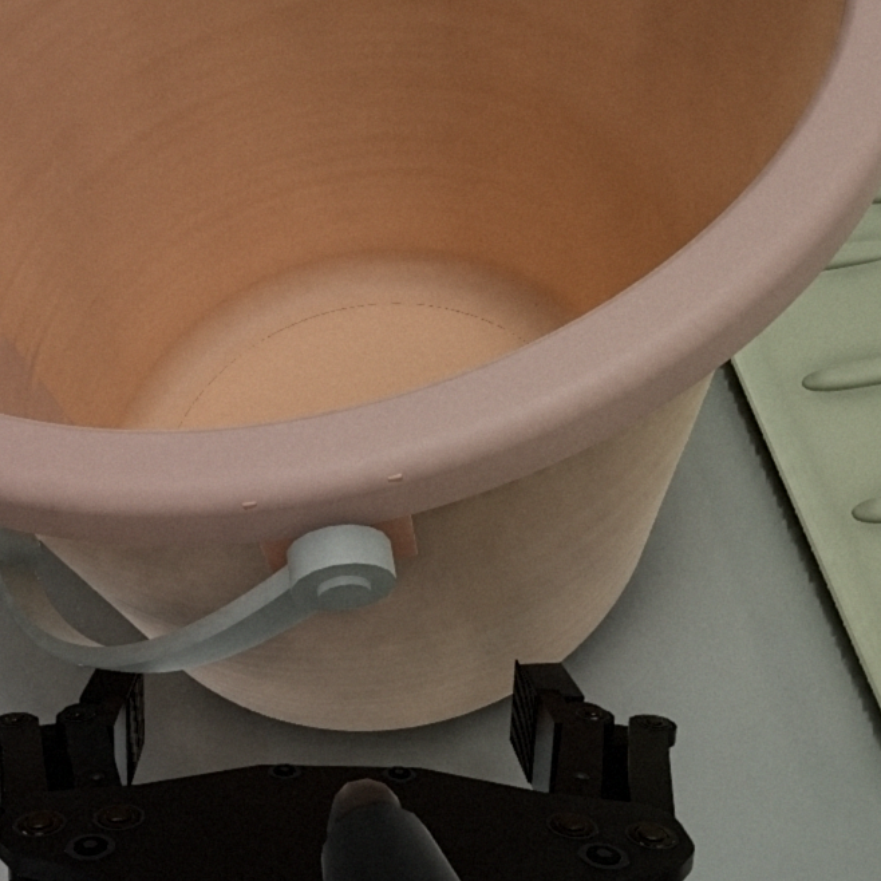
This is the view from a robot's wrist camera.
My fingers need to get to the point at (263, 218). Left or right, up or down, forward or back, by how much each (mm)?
Go 16 millimetres left, 94 millimetres up and 127 millimetres forward.

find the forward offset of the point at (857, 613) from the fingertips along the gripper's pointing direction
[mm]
Something like 43 millimetres.

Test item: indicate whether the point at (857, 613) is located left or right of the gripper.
From what I can see, right.

